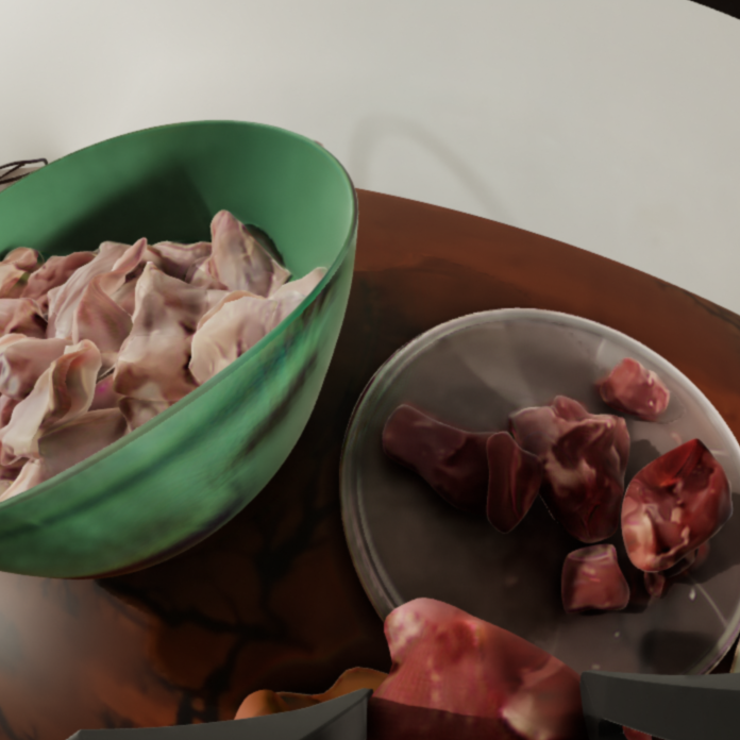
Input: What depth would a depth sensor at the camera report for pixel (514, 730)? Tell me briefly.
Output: Roughly 6.4 cm.
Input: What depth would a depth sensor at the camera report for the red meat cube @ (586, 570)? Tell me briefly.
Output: Roughly 17.7 cm.
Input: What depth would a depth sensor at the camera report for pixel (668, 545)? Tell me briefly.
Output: Roughly 15.8 cm.
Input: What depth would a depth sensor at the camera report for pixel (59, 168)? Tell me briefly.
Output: Roughly 24.6 cm.
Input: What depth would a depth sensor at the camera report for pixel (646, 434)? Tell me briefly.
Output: Roughly 25.4 cm.
